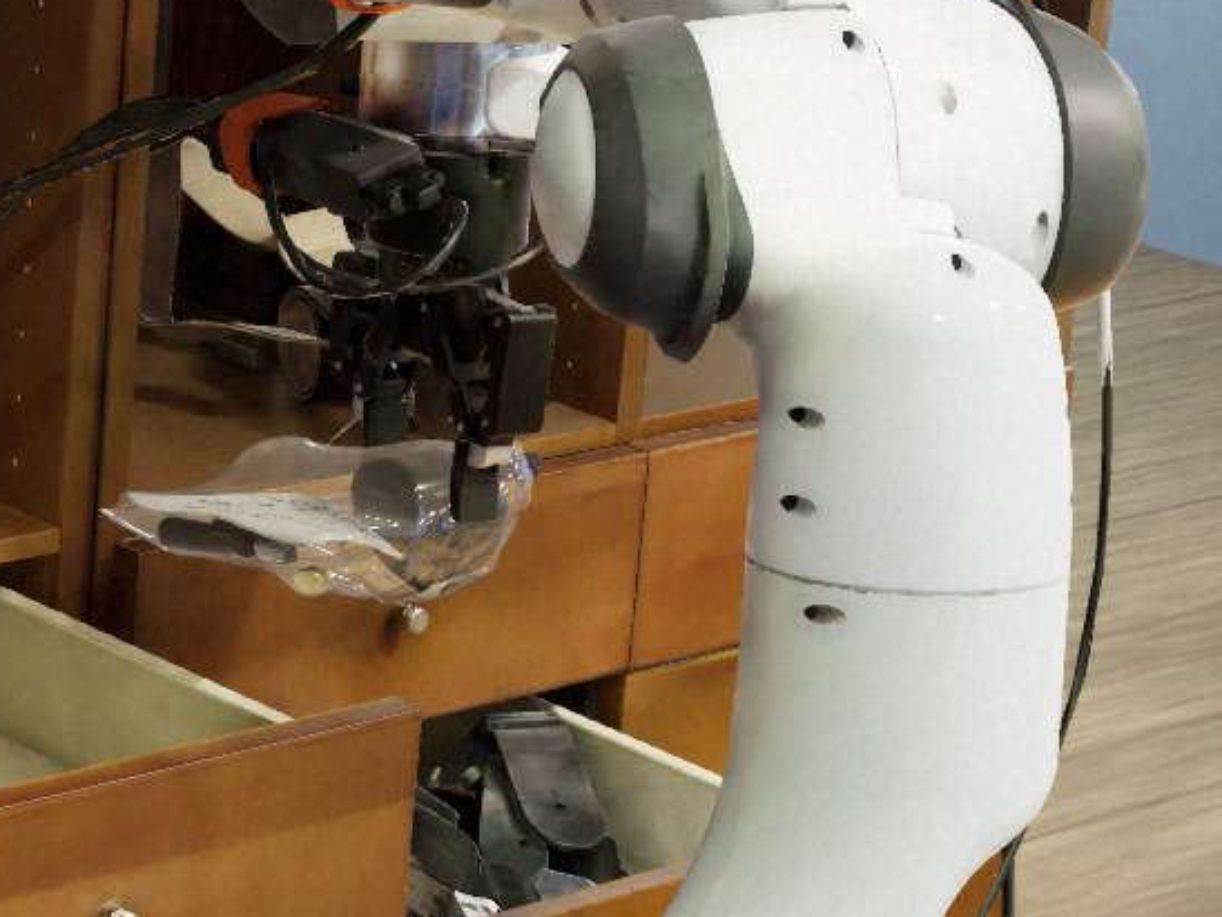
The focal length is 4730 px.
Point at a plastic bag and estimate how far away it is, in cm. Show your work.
Pixel: (324, 541)
Endpoints: (105, 515), (517, 523)
Apparent span = √((517 − 105)² + (523 − 515)²) = 412 px
Physical span ≈ 18.9 cm
Distance = focal length × physical span ÷ apparent span = 4730 × 18.9 ÷ 412 = 217.0 cm
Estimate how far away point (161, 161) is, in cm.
249.6
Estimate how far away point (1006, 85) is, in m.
1.632
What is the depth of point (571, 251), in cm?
162.9
